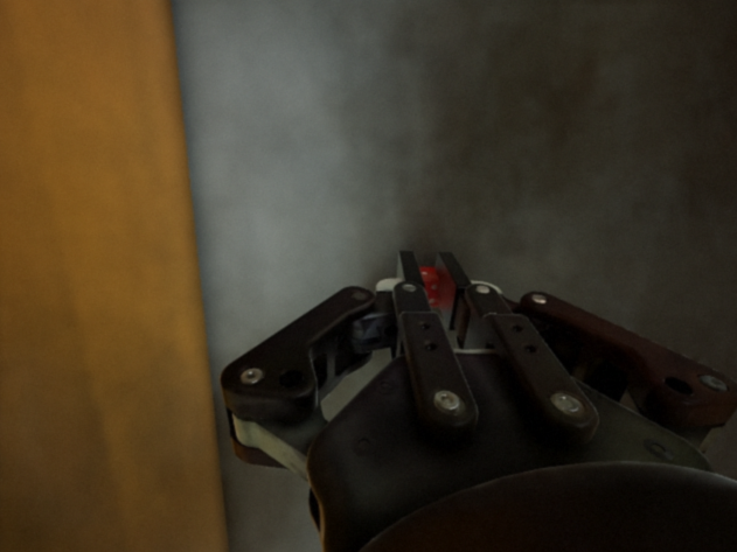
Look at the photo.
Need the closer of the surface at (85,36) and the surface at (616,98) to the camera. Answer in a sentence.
The surface at (85,36) is closer.

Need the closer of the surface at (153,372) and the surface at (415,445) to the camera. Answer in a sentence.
The surface at (415,445) is closer.

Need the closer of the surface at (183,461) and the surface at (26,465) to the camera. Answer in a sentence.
The surface at (26,465) is closer.

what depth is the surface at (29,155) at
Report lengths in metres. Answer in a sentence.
I'd say 0.090 m.

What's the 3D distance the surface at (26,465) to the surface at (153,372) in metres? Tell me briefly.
Close to 0.057 m.

